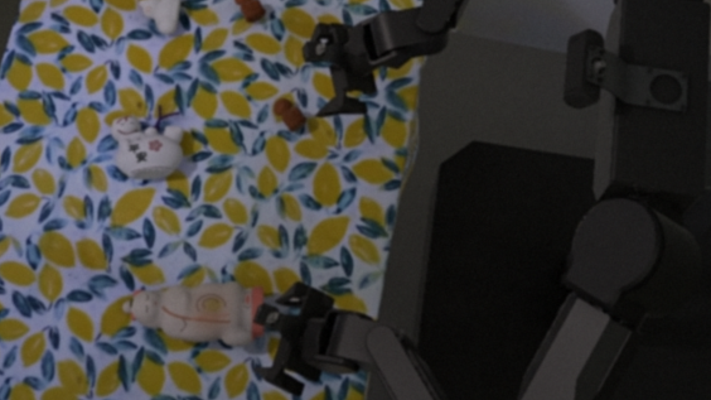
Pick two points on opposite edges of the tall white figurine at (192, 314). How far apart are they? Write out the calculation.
Real span ≈ 8.1 cm
Edges: (192, 288), (192, 340)
Apparent span = 340 - 288 = 52 px
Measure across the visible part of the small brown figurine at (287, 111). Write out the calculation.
Real span ≈ 6.2 cm
Edges: (277, 99), (301, 127)
Apparent span = √((301 - 277)² + (127 - 99)²) = 37 px
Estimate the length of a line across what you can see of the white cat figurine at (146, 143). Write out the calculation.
Real span ≈ 10.2 cm
Edges: (119, 148), (181, 137)
Apparent span = √((181 - 119)² + (148 - 137)²) = 63 px
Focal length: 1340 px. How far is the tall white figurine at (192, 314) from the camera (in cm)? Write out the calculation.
Distance from the camera = focal length × real span / apparent span = 1340 × 8.1 / 52 = 208.7 cm
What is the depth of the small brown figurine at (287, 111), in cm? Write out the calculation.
Distance from the camera = focal length × real span / apparent span = 1340 × 6.2 / 37 = 224.5 cm
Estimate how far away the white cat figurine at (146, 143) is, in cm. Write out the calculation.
Distance from the camera = focal length × real span / apparent span = 1340 × 10.2 / 63 = 217.0 cm
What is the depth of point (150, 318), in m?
2.054
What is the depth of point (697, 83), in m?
1.653
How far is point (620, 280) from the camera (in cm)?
155.6
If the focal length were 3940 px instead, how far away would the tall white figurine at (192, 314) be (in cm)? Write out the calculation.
Distance from the camera = focal length × real span / apparent span = 3940 × 8.1 / 52 = 613.7 cm
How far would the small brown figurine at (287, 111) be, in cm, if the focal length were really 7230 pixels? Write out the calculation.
Distance from the camera = focal length × real span / apparent span = 7230 × 6.2 / 37 = 1211.5 cm
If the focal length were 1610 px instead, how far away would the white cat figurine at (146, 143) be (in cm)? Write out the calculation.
Distance from the camera = focal length × real span / apparent span = 1610 × 10.2 / 63 = 260.7 cm
